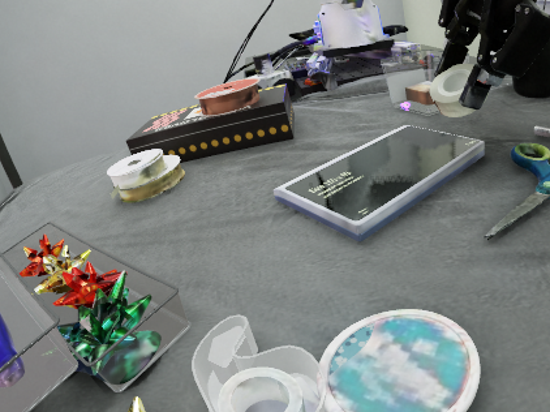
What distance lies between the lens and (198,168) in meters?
0.52

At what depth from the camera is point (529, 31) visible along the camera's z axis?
0.21 meters

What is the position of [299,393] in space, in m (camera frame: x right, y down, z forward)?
(0.009, 0.085, 0.163)

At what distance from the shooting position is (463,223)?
28.0 centimetres

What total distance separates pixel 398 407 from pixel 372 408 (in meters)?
0.01

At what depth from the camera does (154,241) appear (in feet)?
1.22

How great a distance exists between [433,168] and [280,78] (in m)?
0.51

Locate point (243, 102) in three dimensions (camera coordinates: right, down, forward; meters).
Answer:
(-0.046, -0.144, 0.531)

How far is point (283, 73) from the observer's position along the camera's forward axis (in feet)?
2.56

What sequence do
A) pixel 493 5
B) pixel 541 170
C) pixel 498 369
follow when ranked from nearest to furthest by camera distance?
pixel 498 369, pixel 493 5, pixel 541 170

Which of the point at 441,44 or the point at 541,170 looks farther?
the point at 441,44

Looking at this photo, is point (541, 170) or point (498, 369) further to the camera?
point (541, 170)

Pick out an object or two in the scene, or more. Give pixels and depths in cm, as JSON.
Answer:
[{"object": "white ribbon spool", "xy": [127, 174], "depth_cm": 44.2}, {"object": "tape roll", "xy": [445, 86], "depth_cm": 32.3}, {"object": "teal disc", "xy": [429, 360], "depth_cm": 16.2}, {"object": "black glove box", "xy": [241, 132], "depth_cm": 53.4}]

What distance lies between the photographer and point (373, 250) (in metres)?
0.28

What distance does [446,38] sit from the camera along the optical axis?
320 millimetres

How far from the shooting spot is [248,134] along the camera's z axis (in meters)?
0.54

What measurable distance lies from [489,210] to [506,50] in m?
0.13
